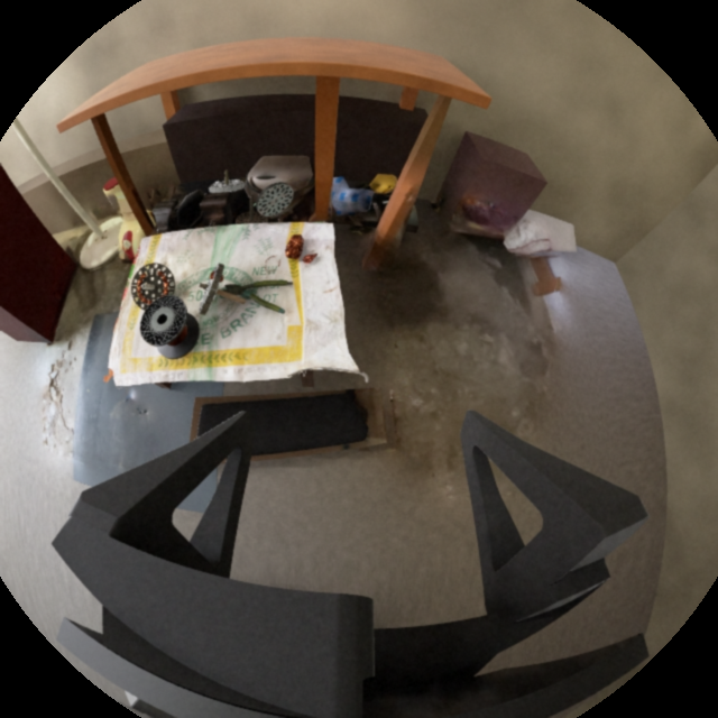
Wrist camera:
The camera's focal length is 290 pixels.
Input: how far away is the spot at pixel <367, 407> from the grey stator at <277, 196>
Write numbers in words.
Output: seven hundred twenty-three millimetres
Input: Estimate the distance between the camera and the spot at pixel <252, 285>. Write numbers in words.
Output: six hundred fifty-five millimetres
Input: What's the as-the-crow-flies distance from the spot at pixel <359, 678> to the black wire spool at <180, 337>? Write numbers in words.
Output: six hundred seventy-seven millimetres
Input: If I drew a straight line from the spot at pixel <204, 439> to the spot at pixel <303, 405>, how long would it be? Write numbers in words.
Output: seven hundred twenty-four millimetres
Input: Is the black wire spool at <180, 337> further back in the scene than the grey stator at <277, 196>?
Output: no
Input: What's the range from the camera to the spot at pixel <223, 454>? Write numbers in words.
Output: eighty-eight millimetres
